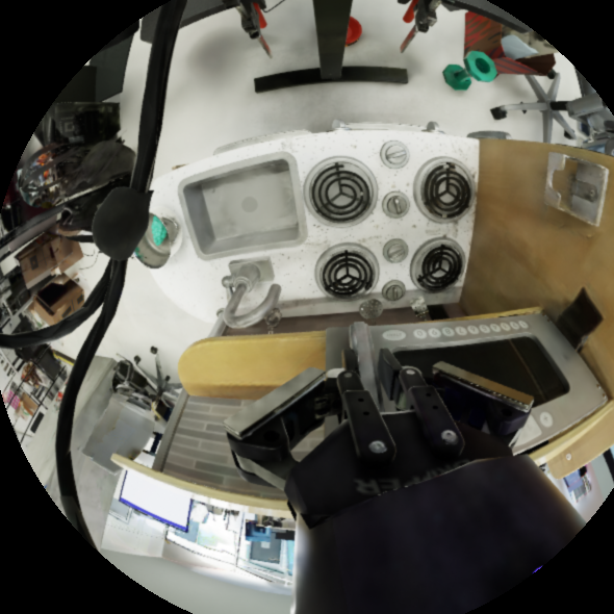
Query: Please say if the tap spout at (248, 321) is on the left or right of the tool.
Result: Left
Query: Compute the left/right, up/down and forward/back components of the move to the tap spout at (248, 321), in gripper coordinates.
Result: 13.6 centimeters left / 1.3 centimeters down / 14.7 centimeters forward
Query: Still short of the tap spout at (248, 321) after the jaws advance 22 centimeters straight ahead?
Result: No
